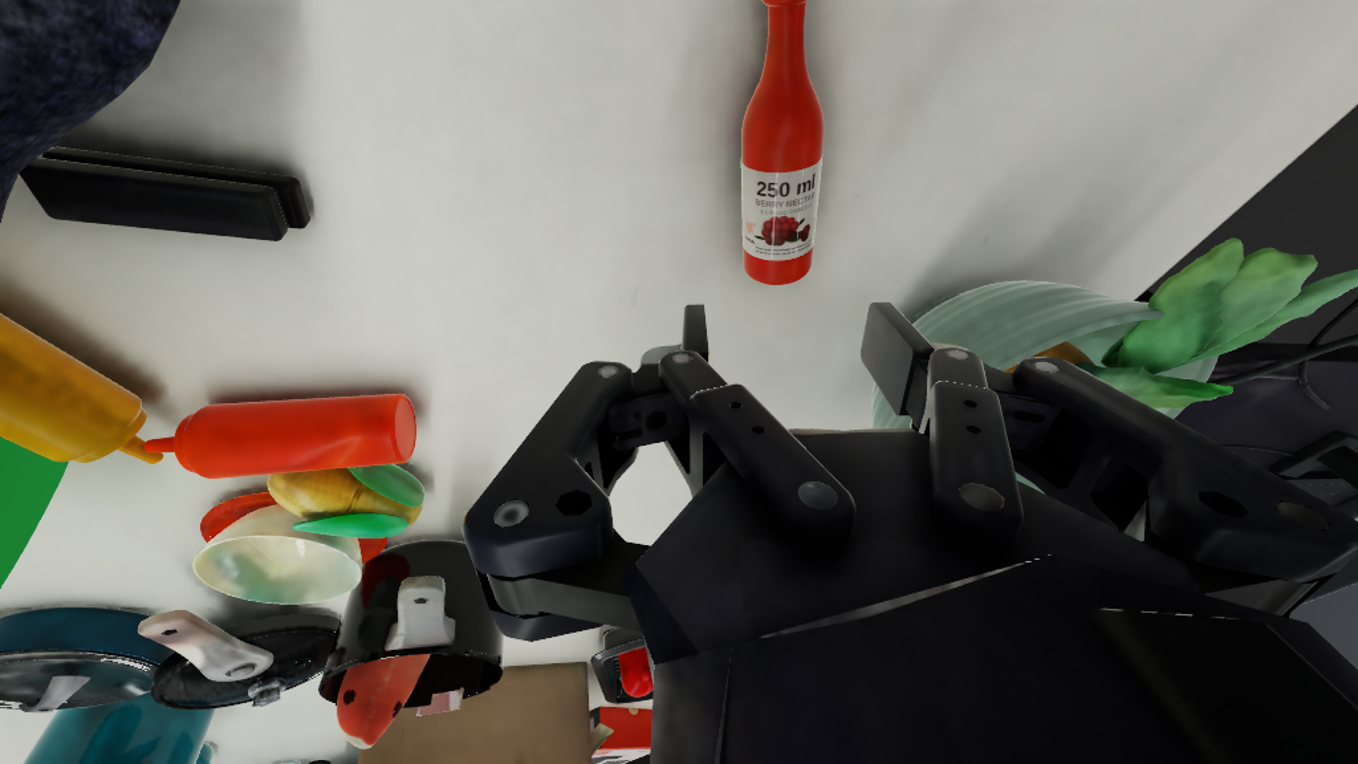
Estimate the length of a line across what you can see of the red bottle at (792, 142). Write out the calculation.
Real size ≈ 3.1 cm
Endpoints: (741, 142), (823, 142)
Size in pixels = 823 - 741 = 82 px
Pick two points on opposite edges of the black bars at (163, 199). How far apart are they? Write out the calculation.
Real size ≈ 2.4 cm
Endpoints: (160, 229), (168, 160)
Size in pixels = √((168 - 160)² + (229 - 160)²) = 69 px
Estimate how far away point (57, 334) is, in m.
0.204
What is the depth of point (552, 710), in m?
0.564
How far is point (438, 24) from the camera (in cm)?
15.7
